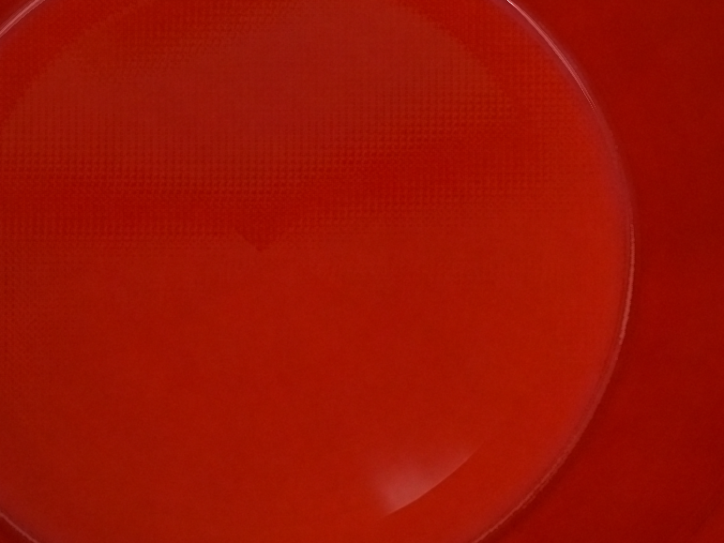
distance camera point [5, 256]
(A) 21 cm (B) 39 cm
=> (B)
distance camera point [158, 322]
(A) 61 cm (B) 39 cm (C) 16 cm (D) 25 cm
=> (B)
distance camera point [230, 277]
(A) 39 cm (B) 82 cm (C) 56 cm
=> (A)
distance camera point [720, 216]
(A) 62 cm (B) 103 cm (C) 37 cm
=> (C)
distance camera point [472, 324]
(A) 39 cm (B) 71 cm (C) 21 cm (D) 12 cm
=> (A)
distance camera point [62, 496]
(A) 38 cm (B) 22 cm (C) 67 cm
=> (A)
Camera-to-point [462, 58] range?
(A) 84 cm (B) 40 cm (C) 177 cm
=> (B)
